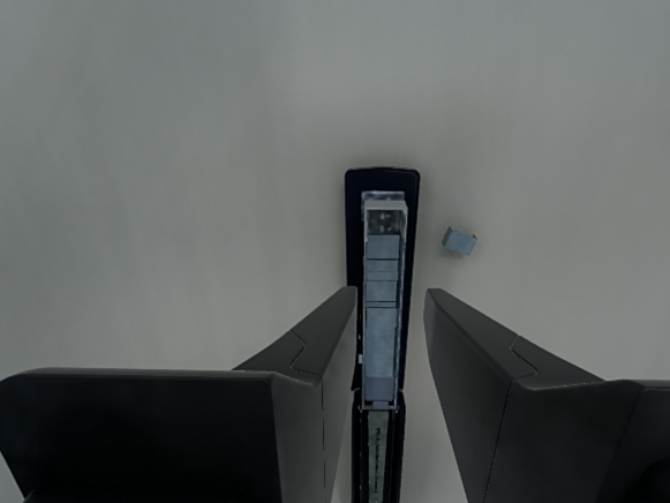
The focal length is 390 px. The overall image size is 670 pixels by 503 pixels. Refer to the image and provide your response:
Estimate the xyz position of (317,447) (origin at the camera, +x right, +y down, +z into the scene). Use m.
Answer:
(-0.002, 0.031, 0.059)

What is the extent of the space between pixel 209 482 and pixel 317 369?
23 millimetres

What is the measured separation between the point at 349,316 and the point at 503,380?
3.5 cm

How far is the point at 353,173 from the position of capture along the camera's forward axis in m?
0.163

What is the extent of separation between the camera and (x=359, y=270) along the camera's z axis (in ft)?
0.586

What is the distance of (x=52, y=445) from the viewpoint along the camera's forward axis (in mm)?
40

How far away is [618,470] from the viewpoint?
3.7 centimetres

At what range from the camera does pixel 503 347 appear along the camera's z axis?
68mm

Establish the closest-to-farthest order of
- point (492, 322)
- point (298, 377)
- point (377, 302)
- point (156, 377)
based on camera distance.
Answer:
1. point (156, 377)
2. point (298, 377)
3. point (492, 322)
4. point (377, 302)

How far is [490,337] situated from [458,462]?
2.9cm

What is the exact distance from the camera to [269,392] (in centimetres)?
3.6

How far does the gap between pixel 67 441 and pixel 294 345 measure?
0.036m

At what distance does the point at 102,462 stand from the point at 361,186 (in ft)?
0.451

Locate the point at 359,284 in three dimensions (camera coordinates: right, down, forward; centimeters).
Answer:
(1.3, 1.7, 18.1)

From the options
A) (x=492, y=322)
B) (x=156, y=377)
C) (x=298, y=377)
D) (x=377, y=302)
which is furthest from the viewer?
(x=377, y=302)

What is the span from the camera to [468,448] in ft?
0.240

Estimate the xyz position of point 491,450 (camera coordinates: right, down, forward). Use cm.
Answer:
(2.7, 3.5, 6.3)

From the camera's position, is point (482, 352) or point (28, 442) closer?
point (28, 442)

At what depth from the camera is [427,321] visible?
0.103 metres

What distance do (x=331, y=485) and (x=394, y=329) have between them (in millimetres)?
96

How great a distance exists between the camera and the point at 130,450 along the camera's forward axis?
40mm
